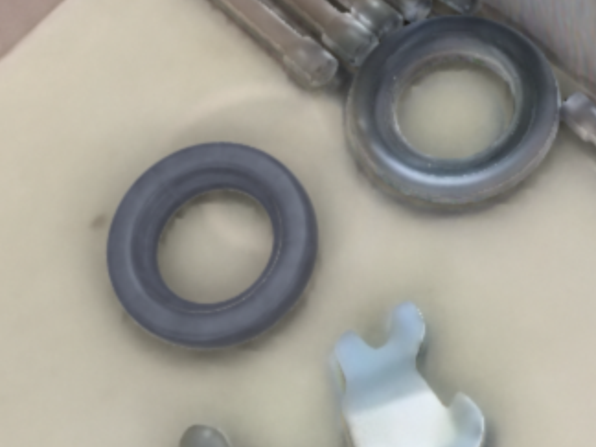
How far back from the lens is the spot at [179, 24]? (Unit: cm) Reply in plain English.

The depth of the spot at [179, 24] is 29.4 cm.

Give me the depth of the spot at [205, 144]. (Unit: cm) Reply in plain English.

The z-distance from the camera to the spot at [205, 144] is 27.3 cm.

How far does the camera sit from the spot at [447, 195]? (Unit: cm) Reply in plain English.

In this image, the depth of the spot at [447, 195] is roughly 25.7 cm.

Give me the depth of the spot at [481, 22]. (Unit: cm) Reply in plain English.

The distance from the camera to the spot at [481, 22] is 26.6 cm.

